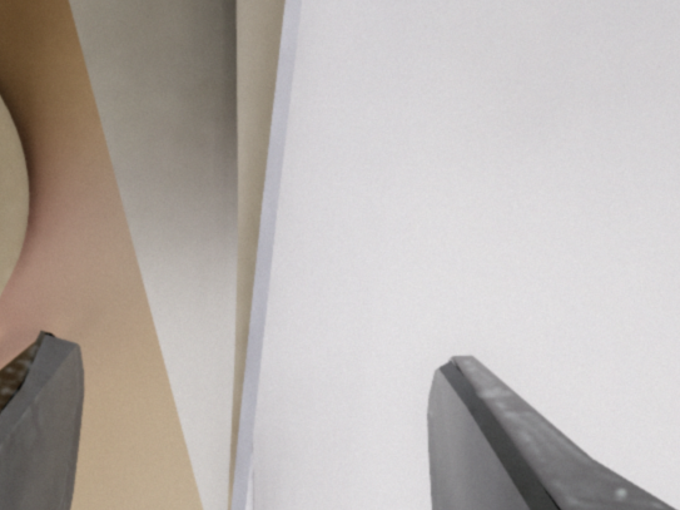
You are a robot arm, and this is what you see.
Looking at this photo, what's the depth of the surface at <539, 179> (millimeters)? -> 180 mm
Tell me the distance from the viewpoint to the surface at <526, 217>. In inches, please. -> 7.2 in
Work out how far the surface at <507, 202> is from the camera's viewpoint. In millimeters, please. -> 182 mm
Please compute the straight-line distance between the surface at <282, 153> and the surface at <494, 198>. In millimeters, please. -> 72 mm
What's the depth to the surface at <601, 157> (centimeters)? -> 17.9 cm
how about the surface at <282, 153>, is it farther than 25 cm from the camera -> No
